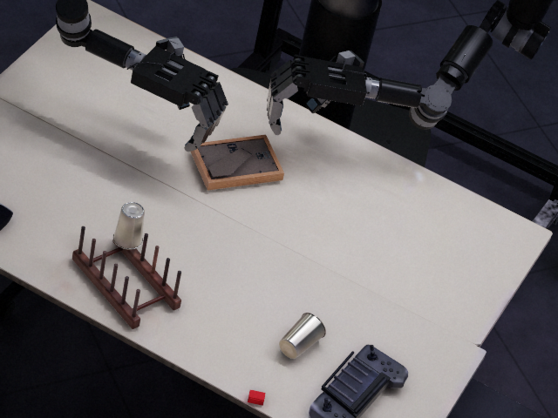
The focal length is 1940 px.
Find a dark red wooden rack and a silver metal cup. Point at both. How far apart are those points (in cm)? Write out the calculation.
Dark red wooden rack: pixel (140, 265), depth ≈ 386.2 cm
Silver metal cup: pixel (133, 213), depth ≈ 384.0 cm
Gap in the image plane ≈ 10.3 cm
Depth gap = 386.2 − 384.0 = 2.2 cm
Total distance = √(gap in the image plane² + depth gap²) = √(10.3² + 2.2²) = 10.5 cm
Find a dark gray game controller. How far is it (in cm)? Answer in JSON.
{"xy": [363, 375], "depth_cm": 374.7}
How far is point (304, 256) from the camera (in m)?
3.99
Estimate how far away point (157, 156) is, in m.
4.12
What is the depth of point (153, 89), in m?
3.94
